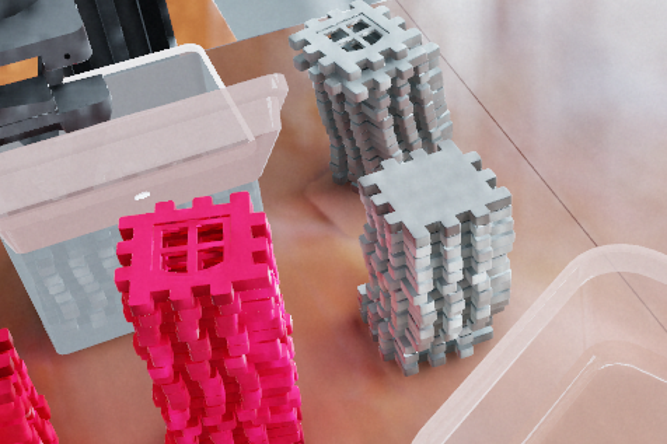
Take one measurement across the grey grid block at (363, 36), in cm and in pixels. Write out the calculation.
Real size ≈ 5.5 cm
Opposite edges: (308, 60), (404, 19)
Apparent size = √((404 - 308)² + (60 - 19)²) = 104 px
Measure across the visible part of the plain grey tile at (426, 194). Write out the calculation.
Real size ≈ 5.4 cm
Opposite edges: (375, 213), (491, 172)
Apparent size = √((491 - 375)² + (213 - 172)²) = 123 px
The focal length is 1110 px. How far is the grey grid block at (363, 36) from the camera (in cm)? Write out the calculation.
Depth = focal length · real size / apparent size = 1110 · 5.5 / 104 = 58.7 cm
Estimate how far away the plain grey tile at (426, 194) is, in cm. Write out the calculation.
Depth = focal length · real size / apparent size = 1110 · 5.4 / 123 = 48.7 cm
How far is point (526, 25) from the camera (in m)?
0.712
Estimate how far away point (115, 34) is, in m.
0.930
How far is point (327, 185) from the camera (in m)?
0.617
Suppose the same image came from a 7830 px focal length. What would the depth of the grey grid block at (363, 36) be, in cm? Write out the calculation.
Depth = focal length · real size / apparent size = 7830 · 5.5 / 104 = 414.1 cm
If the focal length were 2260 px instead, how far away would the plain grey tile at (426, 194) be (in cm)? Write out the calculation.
Depth = focal length · real size / apparent size = 2260 · 5.4 / 123 = 99.2 cm
